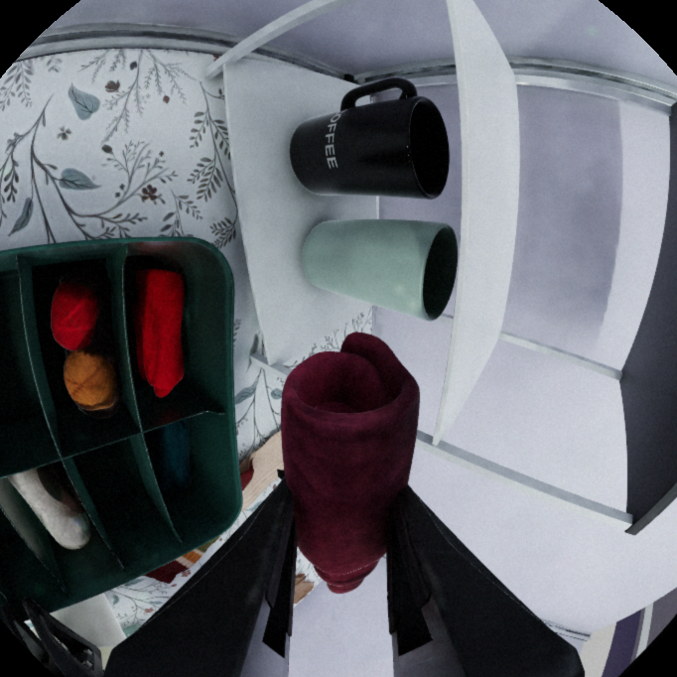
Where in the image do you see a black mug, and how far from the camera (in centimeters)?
[404, 163], 16.8 centimeters

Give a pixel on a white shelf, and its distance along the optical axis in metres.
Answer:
(263, 105), 0.188 metres

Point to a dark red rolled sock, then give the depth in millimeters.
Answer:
(332, 422), 63 millimeters

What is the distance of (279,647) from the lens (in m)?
0.051

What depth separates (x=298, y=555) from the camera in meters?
0.516

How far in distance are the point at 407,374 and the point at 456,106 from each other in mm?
416

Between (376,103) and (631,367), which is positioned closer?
(376,103)

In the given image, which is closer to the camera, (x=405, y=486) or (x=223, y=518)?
(x=405, y=486)

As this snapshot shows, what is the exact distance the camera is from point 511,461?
1.443 feet

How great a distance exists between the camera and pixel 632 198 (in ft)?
0.661

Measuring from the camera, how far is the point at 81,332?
0.121 metres

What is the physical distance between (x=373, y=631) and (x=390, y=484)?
3.159ft

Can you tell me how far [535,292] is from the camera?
337 millimetres

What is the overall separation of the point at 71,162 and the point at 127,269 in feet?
0.310

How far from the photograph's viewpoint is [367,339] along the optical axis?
105 millimetres

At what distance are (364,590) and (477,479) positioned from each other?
58.6 cm

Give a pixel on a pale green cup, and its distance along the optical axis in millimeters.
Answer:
[338, 248], 241 millimeters

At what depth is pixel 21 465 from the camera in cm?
9.1

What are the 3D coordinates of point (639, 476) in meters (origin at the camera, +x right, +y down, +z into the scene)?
(0.211, 0.094, 0.115)

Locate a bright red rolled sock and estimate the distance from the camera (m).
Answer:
[167,298], 0.173 m

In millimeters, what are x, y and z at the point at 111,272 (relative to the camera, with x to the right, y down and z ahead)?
(-144, -43, 149)
